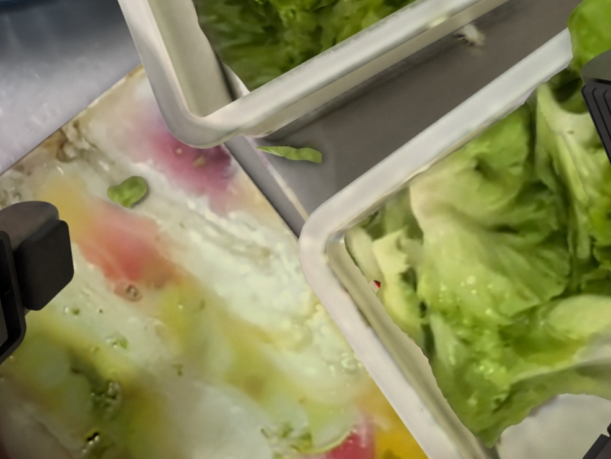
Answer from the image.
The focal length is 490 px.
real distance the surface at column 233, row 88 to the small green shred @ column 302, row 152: 6.5 centimetres.
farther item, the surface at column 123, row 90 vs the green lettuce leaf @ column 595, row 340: The surface at column 123, row 90.
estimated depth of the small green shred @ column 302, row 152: 33.0 centimetres.
